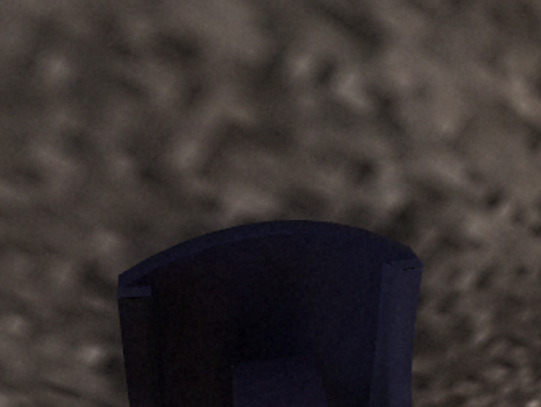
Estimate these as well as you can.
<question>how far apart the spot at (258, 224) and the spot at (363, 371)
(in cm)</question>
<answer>About 3.2cm.</answer>
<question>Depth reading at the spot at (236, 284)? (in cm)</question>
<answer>About 7.4cm.</answer>
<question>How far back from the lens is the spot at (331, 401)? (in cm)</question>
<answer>About 8.9cm.</answer>
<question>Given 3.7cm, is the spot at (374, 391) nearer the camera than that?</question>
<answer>No.</answer>
